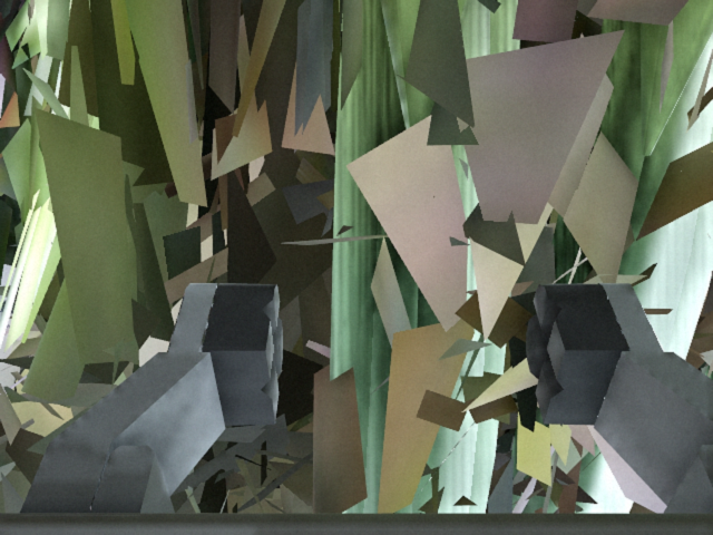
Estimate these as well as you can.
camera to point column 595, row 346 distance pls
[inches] 3.9in.
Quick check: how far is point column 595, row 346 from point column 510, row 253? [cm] 2.9cm.
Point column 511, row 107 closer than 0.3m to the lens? Yes.
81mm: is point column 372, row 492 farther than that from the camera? Yes.
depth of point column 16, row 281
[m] 0.176m.
